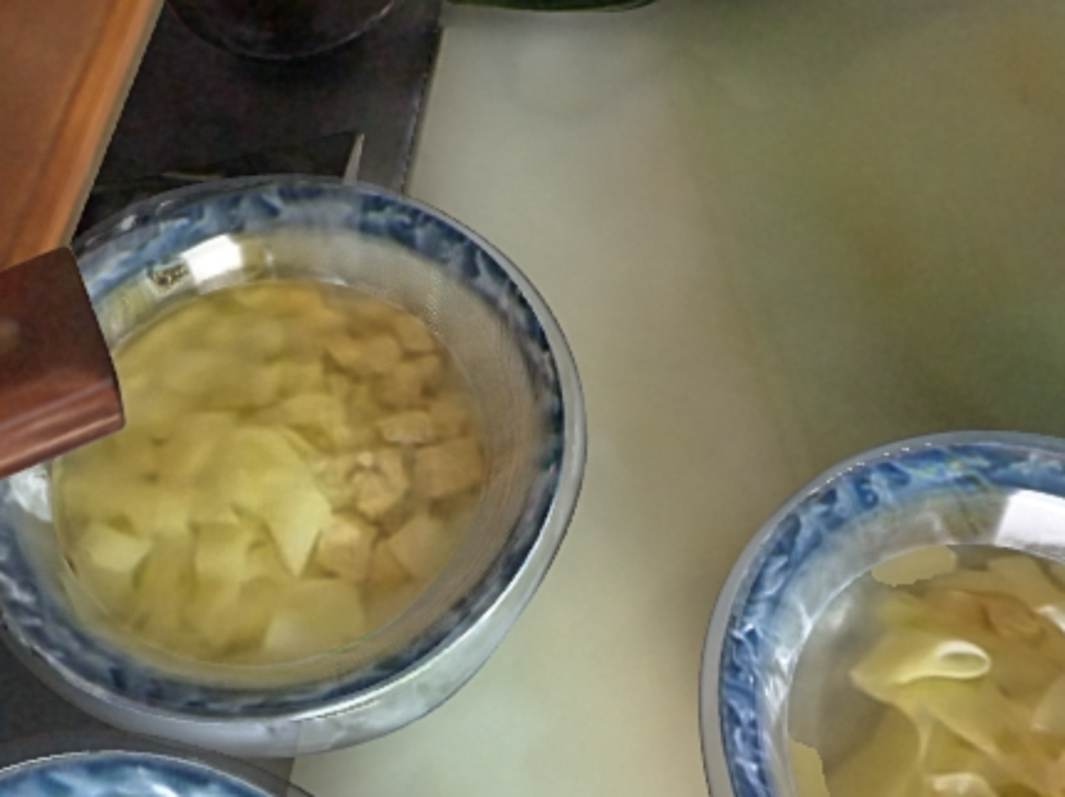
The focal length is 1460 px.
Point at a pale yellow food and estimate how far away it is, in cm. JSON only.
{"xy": [283, 516], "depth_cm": 49.2}
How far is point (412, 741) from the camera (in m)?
0.505
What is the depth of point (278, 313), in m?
0.545
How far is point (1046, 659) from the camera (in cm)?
47.5
